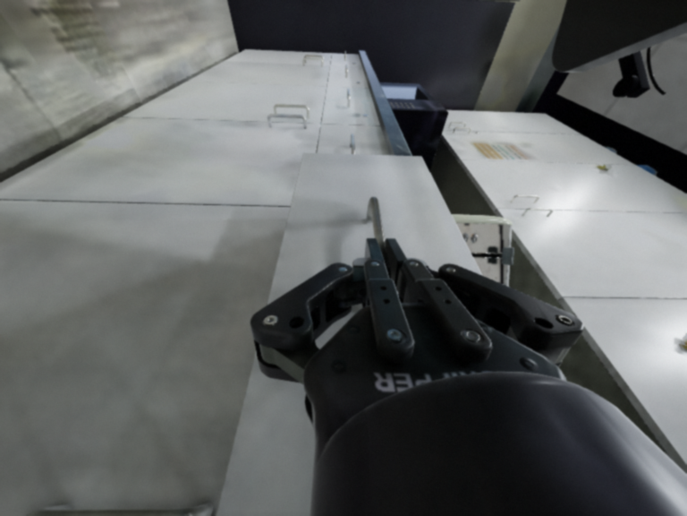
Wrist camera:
- more distant: the cabinet door @ (584, 269) or the spot at (678, 433): The cabinet door @ (584, 269).
- the spot at (109, 190) camera depth: 41.8cm.
- the spot at (334, 112) or the spot at (257, 81) in front: The spot at (334, 112).
- the spot at (428, 159) distance from viewpoint: 123.5cm.
- the spot at (143, 46) depth estimate: 79.6cm.
